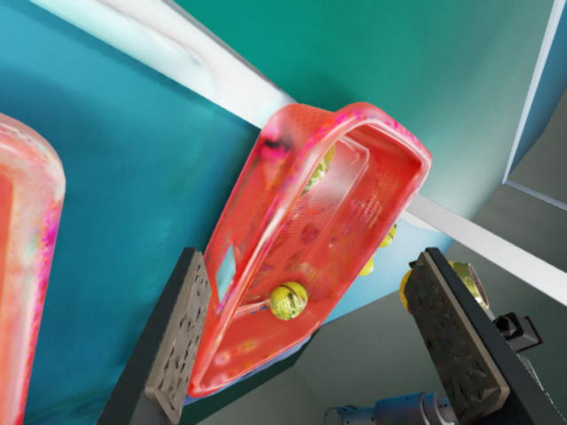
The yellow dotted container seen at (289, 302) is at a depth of 405 millimeters.
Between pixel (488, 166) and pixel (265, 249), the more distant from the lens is pixel (488, 166).
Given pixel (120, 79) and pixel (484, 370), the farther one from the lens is pixel (120, 79).
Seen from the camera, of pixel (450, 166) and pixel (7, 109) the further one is pixel (450, 166).
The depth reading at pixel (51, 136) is 150 millimeters.
